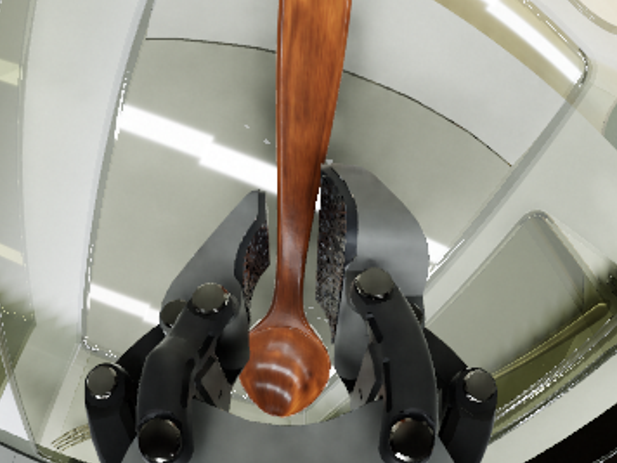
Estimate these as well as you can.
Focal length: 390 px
### How much distance separates the camera from the brown wooden spoon at (305, 117)? In cm, please. Round it.
around 11 cm

### What's the 3D distance the surface at (127, 423) to the surface at (288, 399)? In cm, please. Round it.
around 13 cm

### Tell me the distance between the camera and the surface at (404, 281). In cm, please. Round it.
around 9 cm

### How far is the surface at (331, 238) from me, looking through this camera? In cm, please. Round it.
around 11 cm

### How far off is the surface at (127, 423) from whoever took this picture? In cm, please. Round it.
around 7 cm

### At what distance from the camera does the surface at (326, 210) appear? In cm, please. Round it.
around 10 cm

### What's the depth to the surface at (6, 406)? In cm, please. Round it.
around 28 cm

